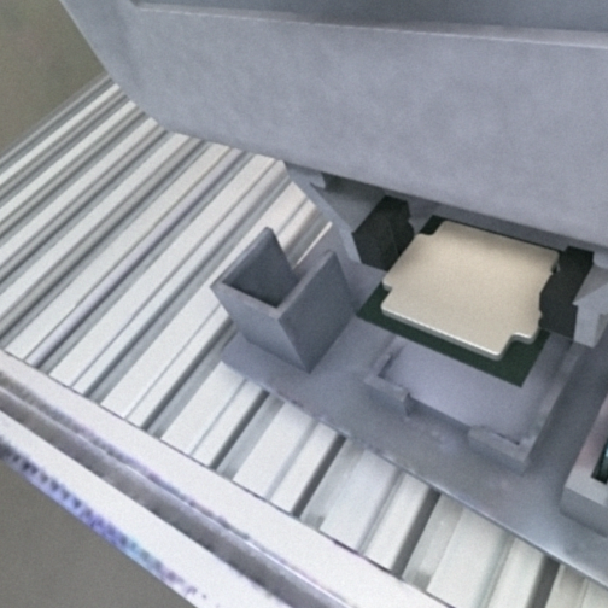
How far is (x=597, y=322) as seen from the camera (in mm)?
121

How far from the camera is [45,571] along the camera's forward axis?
3.751 feet

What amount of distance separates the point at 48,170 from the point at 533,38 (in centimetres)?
41.1

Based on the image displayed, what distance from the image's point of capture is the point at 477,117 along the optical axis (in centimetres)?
8.9

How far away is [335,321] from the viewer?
0.22m

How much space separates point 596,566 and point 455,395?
0.216 feet

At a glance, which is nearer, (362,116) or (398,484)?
(362,116)

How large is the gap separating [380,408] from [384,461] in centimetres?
2.0

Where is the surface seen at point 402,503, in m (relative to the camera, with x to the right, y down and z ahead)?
(0.035, 0.069, 0.184)

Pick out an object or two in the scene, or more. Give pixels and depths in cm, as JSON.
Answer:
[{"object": "silver processor chip", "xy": [481, 286], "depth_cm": 15.2}]

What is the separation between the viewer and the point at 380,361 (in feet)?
0.66

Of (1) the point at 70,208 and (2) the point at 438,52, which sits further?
(1) the point at 70,208

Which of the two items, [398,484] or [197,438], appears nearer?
[398,484]

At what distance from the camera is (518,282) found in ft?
0.49

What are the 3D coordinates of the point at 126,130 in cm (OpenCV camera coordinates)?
(-13.3, -13.1, 42.1)

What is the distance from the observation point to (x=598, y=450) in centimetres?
14.5

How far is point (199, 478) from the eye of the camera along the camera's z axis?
0.22m

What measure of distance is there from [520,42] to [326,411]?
158 millimetres
